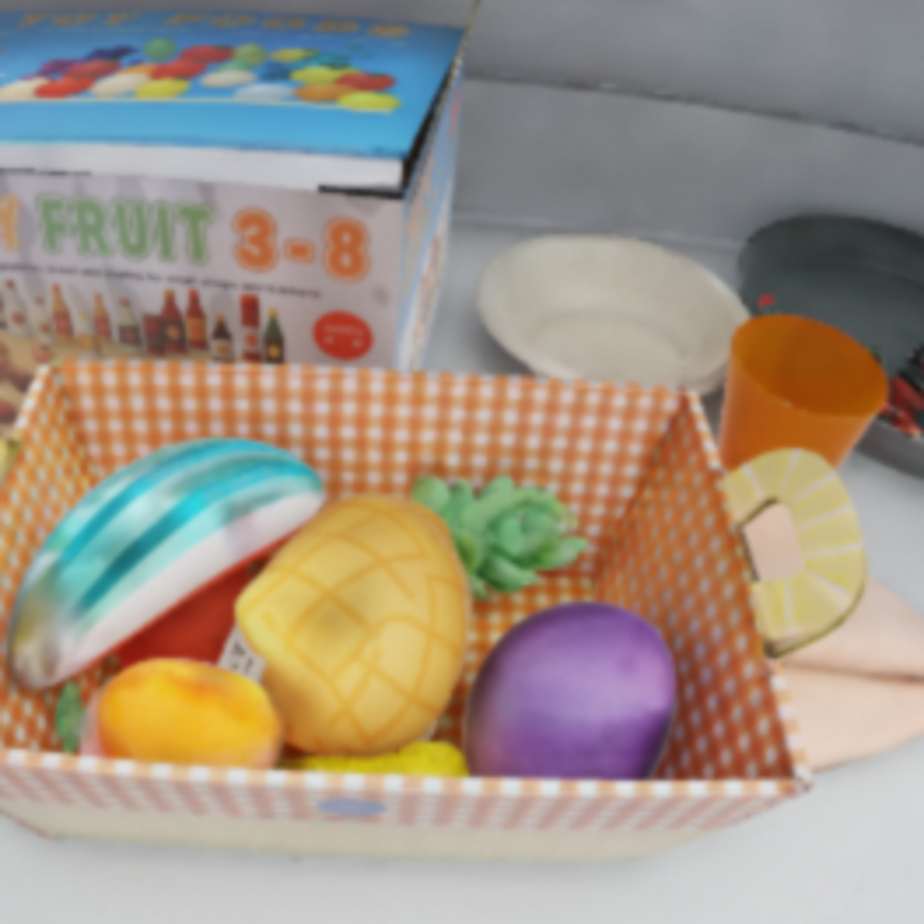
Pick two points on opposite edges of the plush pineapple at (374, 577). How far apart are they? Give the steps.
Real span ≈ 7.1 cm
Edges: (311, 521), (465, 657)
Span in pixels = √((465 − 311)² + (657 − 521)²) = 205 px
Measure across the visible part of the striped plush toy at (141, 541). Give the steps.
Real span ≈ 5.1 cm
Edges: (102, 480), (181, 602)
Span in pixels = √((181 − 102)² + (602 − 480)²) = 145 px
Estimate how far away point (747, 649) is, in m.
0.320
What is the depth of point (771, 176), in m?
0.628
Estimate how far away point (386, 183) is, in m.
0.354
